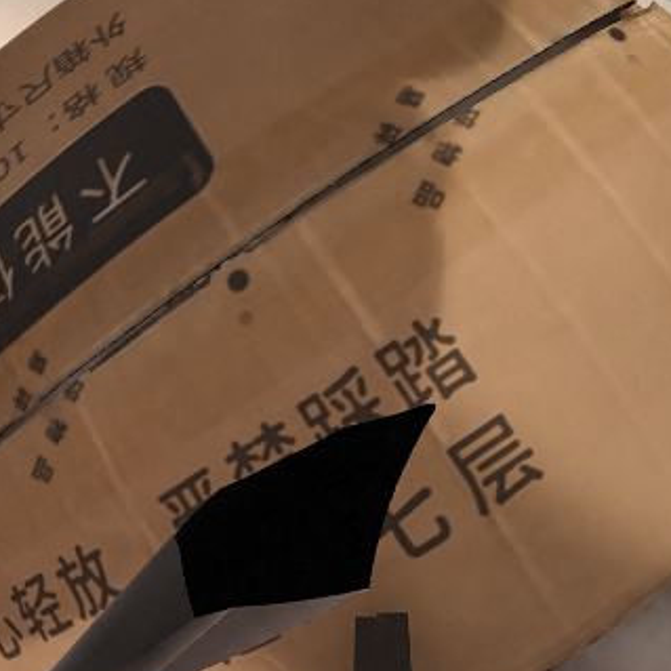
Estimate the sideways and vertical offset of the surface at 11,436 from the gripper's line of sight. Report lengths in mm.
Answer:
Left 112 millimetres / up 19 millimetres.
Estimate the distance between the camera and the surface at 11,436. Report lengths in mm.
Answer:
~146 millimetres.
